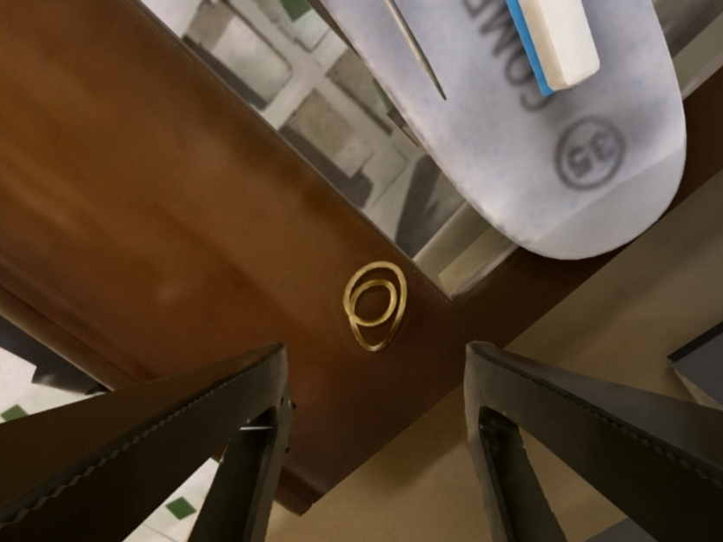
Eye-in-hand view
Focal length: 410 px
1. Any idea how wide the twisted rubber band is? Use meters.
Close to 0.018 m.
2. Depth to the twisted rubber band, please. Use meters.
Close to 0.118 m.
